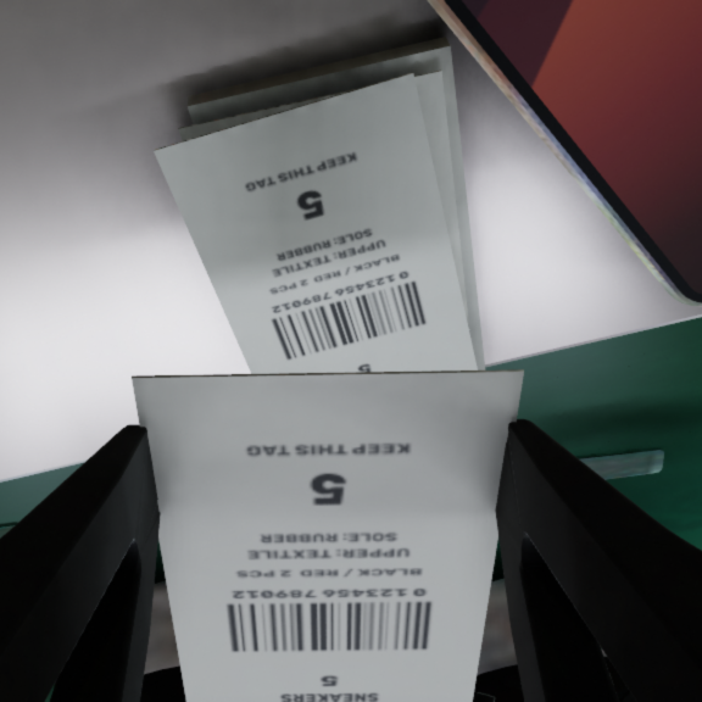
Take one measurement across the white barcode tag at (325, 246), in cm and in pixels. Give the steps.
Actual size ≈ 4.6 cm
Edge pixels: (207, 272), (445, 220)
Size in the image = sqrt((445 - 207)^2 + (272 - 220)^2) = 244 px
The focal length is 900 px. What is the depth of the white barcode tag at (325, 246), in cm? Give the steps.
Depth = focal length * actual size / size in the image = 900 * 4.6 / 244 = 17.0 cm
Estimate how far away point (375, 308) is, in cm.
18.0
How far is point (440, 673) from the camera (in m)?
0.140
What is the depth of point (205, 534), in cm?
12.1
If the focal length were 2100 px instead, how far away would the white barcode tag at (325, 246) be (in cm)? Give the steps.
Depth = focal length * actual size / size in the image = 2100 * 4.6 / 244 = 39.6 cm
